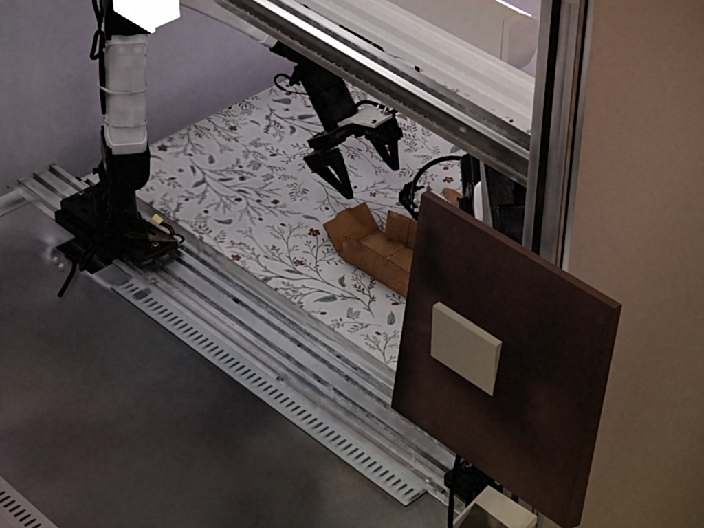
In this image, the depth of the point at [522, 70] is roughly 10 ft.
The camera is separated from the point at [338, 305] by 8 ft.
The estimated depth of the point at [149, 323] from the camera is 8 ft.
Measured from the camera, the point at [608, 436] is 6 ft away.
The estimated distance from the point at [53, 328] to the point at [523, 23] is 4 ft.
